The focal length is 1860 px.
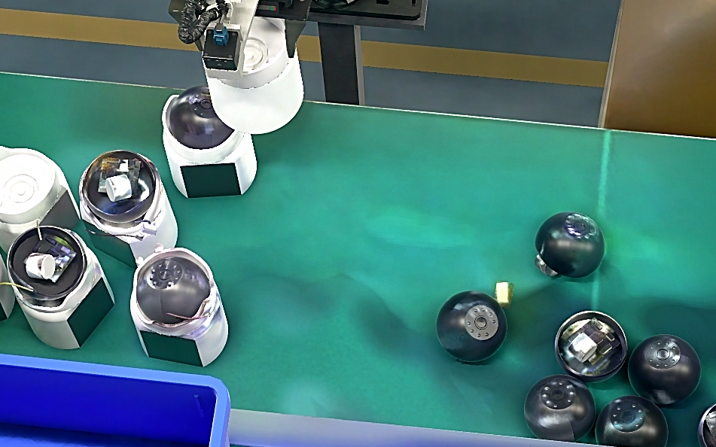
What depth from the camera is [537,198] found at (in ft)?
6.61

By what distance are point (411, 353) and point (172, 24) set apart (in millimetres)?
1186

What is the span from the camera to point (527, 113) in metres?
2.90

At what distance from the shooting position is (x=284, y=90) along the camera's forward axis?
1812mm

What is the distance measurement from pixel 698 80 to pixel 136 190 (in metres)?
0.77

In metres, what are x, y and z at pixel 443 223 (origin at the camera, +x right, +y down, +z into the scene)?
(0.093, 0.000, 2.005)

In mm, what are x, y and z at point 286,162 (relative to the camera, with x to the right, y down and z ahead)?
(-79, -67, 2040)

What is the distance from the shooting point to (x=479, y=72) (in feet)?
9.61

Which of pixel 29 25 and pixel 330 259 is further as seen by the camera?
pixel 29 25

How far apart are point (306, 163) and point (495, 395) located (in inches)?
13.20

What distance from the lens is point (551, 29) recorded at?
2.96 metres

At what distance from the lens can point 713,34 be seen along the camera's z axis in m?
2.31

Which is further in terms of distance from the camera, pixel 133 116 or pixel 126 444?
pixel 133 116

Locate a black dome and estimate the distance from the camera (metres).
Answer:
[473, 315], 1.902 metres

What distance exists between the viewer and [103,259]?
1999 millimetres

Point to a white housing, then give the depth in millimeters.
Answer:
(230, 174), 1977 millimeters

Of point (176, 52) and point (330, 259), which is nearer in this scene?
point (330, 259)

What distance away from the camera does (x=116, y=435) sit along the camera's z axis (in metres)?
1.65

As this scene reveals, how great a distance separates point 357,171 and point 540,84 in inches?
37.16
